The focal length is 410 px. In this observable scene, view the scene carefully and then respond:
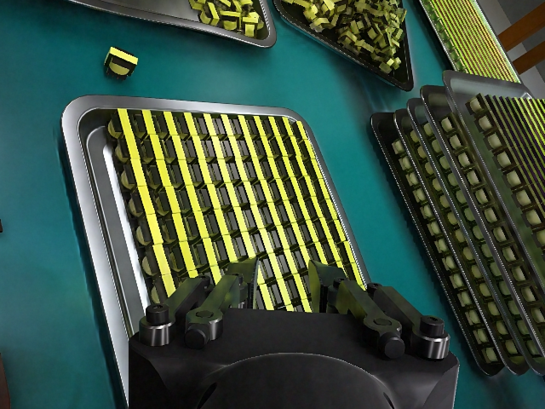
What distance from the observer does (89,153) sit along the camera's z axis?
342mm

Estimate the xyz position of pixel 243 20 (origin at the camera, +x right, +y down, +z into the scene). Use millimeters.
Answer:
(-34, -217, 487)

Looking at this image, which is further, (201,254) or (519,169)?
(519,169)

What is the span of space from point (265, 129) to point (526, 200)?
0.311 metres

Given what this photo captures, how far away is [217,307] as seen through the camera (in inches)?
4.96

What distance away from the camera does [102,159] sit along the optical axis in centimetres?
34.7

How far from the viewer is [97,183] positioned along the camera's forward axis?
0.336m

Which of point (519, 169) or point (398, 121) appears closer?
point (519, 169)

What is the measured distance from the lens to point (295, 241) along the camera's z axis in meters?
0.409

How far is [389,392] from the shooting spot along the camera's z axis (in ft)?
0.315

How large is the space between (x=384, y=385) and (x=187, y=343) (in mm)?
52

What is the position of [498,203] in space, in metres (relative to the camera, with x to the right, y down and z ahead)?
(0.268, -0.002, 0.490)

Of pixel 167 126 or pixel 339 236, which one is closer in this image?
pixel 167 126

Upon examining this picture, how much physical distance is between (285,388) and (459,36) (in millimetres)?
975

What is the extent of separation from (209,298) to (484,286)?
1.613 feet

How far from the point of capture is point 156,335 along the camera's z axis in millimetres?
112

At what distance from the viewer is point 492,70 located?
91.0 centimetres
